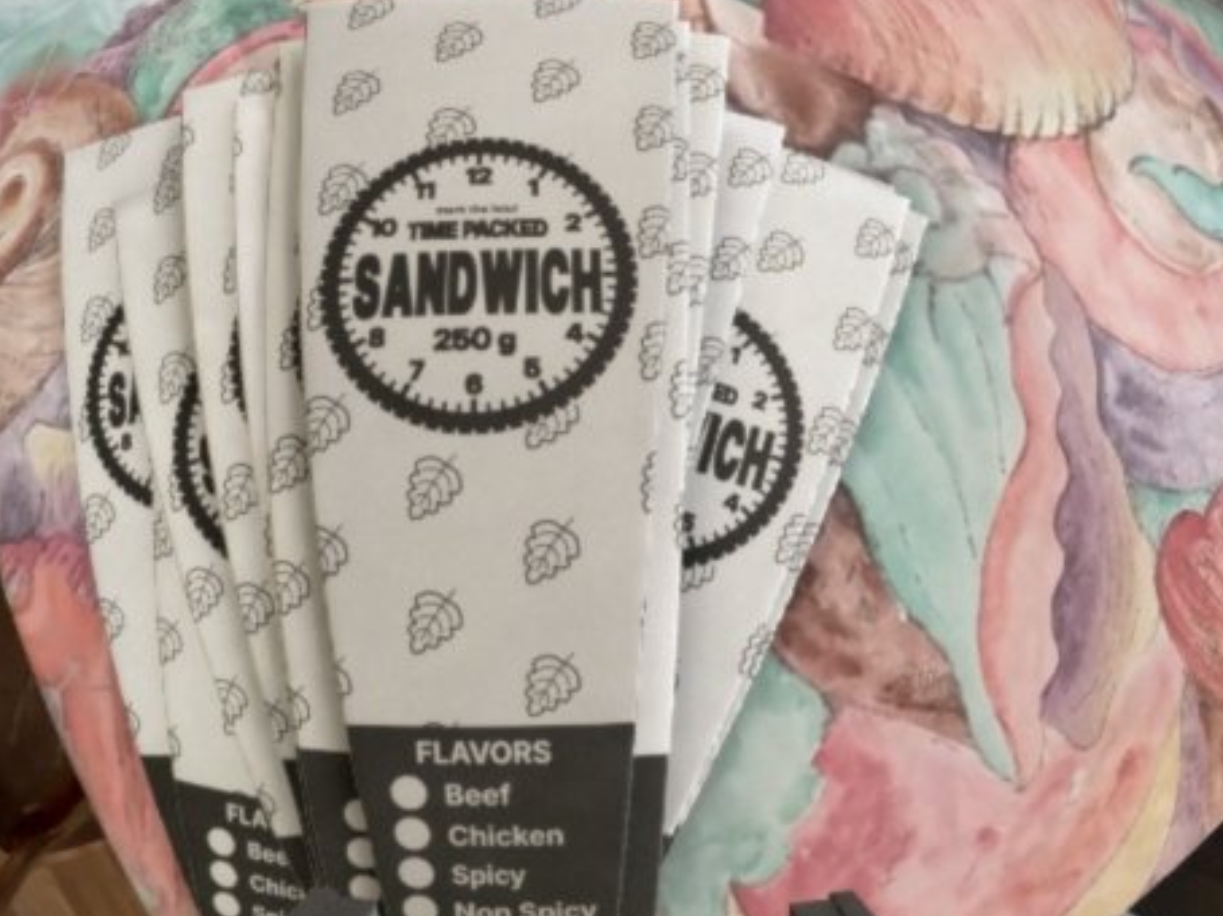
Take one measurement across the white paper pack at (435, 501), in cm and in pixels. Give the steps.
True size ~ 8.2 cm
Opposite edges: (312, 498), (651, 509)
Size in pixels = sqrt((651 - 312)**2 + (509 - 498)**2) = 339 px
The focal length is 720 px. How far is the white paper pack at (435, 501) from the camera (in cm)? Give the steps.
Depth = focal length * true size / size in pixels = 720 * 8.2 / 339 = 17.4 cm
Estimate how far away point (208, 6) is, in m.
0.20
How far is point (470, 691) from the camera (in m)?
0.17
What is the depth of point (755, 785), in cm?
19.8
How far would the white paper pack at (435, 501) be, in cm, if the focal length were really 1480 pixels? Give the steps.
Depth = focal length * true size / size in pixels = 1480 * 8.2 / 339 = 35.8 cm
